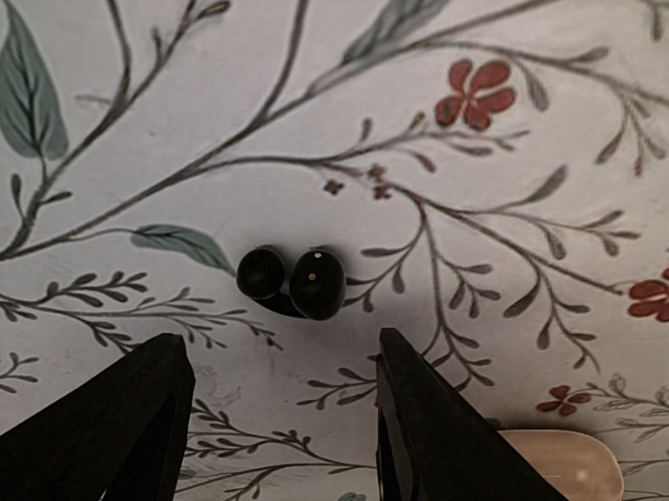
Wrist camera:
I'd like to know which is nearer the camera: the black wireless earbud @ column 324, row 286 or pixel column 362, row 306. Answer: the black wireless earbud @ column 324, row 286
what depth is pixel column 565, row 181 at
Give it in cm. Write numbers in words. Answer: eleven centimetres
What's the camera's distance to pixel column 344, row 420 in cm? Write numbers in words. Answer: seventeen centimetres
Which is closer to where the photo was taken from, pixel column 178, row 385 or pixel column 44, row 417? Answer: pixel column 44, row 417
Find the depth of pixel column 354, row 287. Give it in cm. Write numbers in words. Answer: thirteen centimetres
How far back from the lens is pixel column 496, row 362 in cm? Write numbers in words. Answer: fifteen centimetres
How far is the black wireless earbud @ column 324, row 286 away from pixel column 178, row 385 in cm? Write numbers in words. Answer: four centimetres
